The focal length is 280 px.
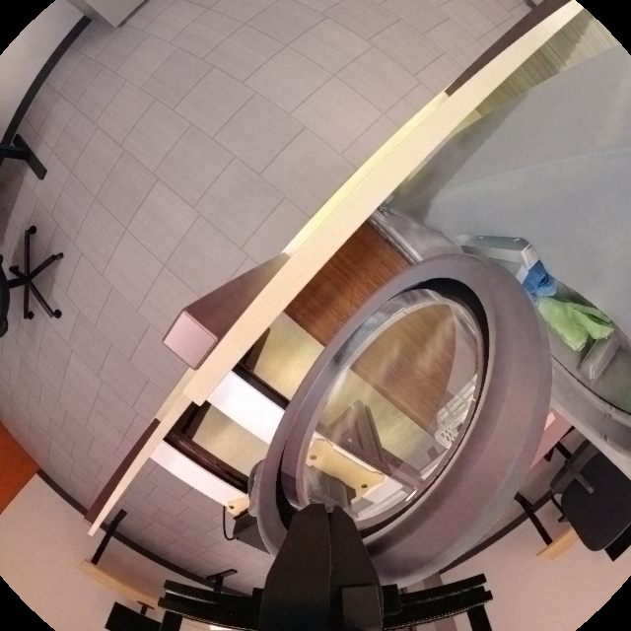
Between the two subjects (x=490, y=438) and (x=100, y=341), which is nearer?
(x=490, y=438)

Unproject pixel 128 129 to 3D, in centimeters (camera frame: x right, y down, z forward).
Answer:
(-96.7, -96.2, 100.7)

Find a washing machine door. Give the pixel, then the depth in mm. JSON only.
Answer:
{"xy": [388, 373], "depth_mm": 185}

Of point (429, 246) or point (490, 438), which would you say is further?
point (429, 246)

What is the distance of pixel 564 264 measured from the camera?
0.312 feet

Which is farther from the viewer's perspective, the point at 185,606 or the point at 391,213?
the point at 391,213

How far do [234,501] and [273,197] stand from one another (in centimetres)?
112.2

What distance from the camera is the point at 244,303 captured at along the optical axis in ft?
0.500

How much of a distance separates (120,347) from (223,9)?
2.013m

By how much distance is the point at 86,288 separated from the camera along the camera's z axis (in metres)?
1.230

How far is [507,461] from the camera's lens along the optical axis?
0.216ft

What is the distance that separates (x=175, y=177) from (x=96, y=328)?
975 millimetres

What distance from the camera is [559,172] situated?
0.060m

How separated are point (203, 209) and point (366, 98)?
915mm

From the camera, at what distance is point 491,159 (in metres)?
0.112

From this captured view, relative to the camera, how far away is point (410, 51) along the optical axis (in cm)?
92.1

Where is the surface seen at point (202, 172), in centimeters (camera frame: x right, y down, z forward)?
(-51.5, -65.4, 110.0)

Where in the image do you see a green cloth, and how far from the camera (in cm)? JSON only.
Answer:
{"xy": [579, 321], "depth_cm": 22.0}

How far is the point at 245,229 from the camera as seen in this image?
3.871ft
